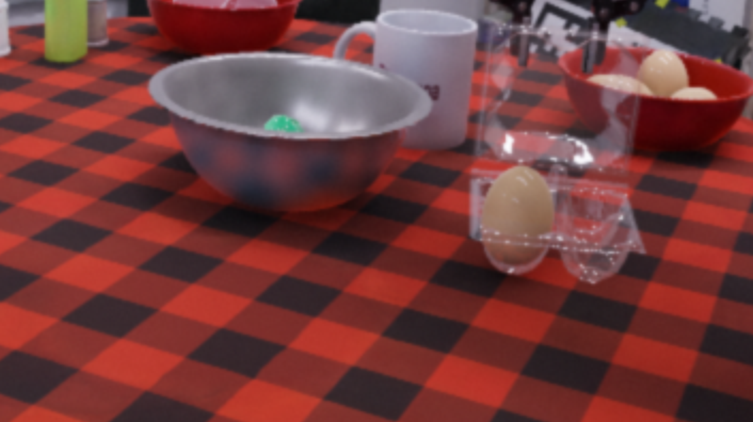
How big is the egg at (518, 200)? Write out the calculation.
True size ≈ 4.3 cm
Opposite edges: (518, 166), (518, 234)
Apparent size = 234 - 166 = 68 px
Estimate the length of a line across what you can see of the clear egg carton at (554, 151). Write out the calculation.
True size ≈ 10.5 cm
Opposite edges: (474, 147), (631, 156)
Apparent size = sqrt((631 - 474)^2 + (156 - 147)^2) = 157 px
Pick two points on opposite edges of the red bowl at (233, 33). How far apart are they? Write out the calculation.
True size ≈ 13.9 cm
Opposite edges: (149, 10), (289, 24)
Apparent size = sqrt((289 - 149)^2 + (24 - 10)^2) = 141 px
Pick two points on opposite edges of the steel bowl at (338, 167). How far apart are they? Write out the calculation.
True size ≈ 15.7 cm
Opposite edges: (175, 132), (406, 132)
Apparent size = 406 - 175 = 231 px
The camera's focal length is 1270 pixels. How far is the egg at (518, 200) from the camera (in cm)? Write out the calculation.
Distance = focal length * true size / apparent size = 1270 * 4.3 / 68 = 80.3 cm
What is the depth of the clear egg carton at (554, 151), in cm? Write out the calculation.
Distance = focal length * true size / apparent size = 1270 * 10.5 / 157 = 84.9 cm
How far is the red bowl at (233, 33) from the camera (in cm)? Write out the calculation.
Distance = focal length * true size / apparent size = 1270 * 13.9 / 141 = 125.2 cm
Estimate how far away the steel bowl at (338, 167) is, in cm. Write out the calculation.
Distance = focal length * true size / apparent size = 1270 * 15.7 / 231 = 86.3 cm
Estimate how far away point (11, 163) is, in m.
0.941
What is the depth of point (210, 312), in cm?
72.9
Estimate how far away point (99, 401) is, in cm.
63.0
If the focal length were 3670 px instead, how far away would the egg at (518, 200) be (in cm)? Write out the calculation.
Distance = focal length * true size / apparent size = 3670 * 4.3 / 68 = 232.1 cm
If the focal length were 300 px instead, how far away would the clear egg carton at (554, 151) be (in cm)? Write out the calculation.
Distance = focal length * true size / apparent size = 300 * 10.5 / 157 = 20.1 cm
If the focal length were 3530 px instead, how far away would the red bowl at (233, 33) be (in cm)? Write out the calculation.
Distance = focal length * true size / apparent size = 3530 * 13.9 / 141 = 348.0 cm
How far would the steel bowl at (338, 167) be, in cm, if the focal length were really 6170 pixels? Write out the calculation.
Distance = focal length * true size / apparent size = 6170 * 15.7 / 231 = 419.3 cm
